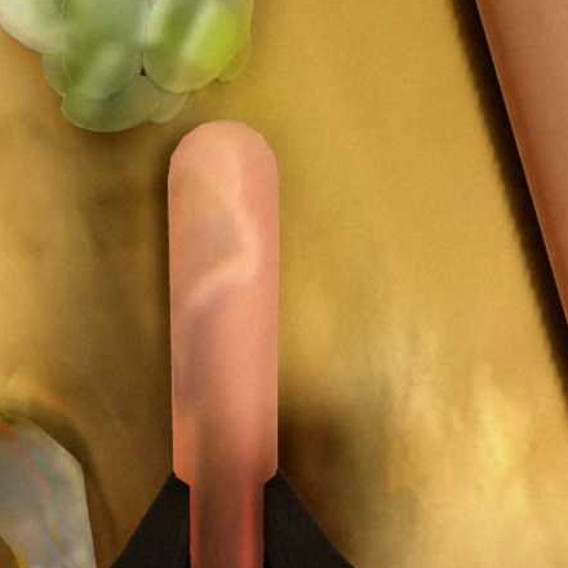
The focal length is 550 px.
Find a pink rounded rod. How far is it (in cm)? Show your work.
Pixel: (231, 350)
Endpoints: (171, 392), (277, 392)
Apparent size = 277 - 171 = 106 px
Physical size ~ 1.8 cm
Distance from the camera = focal length * physical size / apparent size = 550 * 1.8 / 106 = 9.3 cm
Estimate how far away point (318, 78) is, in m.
0.107
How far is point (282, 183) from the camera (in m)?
0.111
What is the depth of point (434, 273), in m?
0.110
